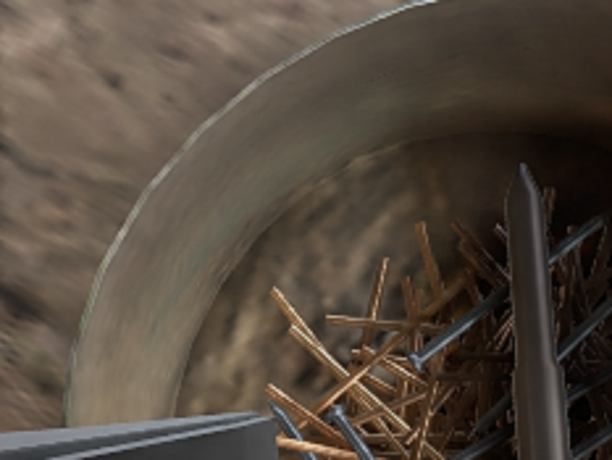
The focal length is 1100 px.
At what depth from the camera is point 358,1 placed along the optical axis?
195 mm

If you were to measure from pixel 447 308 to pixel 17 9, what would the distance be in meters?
0.10

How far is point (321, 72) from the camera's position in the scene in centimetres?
14.7

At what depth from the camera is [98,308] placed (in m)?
0.14

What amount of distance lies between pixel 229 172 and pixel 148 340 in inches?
1.04

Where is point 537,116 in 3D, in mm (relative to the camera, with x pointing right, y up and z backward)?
(38, 19, -179)

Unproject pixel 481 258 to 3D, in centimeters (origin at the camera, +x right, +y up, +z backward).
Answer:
(2.8, -0.5, -17.6)

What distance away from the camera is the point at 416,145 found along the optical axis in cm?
18.6

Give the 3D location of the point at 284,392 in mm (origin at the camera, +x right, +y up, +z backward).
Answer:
(-3, -26, -177)

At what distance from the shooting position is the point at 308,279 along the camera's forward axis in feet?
0.60

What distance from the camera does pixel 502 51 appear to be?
0.514 feet

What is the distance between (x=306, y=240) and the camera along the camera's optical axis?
0.18m

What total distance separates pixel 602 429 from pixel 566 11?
62 mm

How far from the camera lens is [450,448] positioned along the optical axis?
17.0cm

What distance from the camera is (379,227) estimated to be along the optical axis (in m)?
0.18

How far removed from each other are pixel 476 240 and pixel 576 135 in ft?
0.08
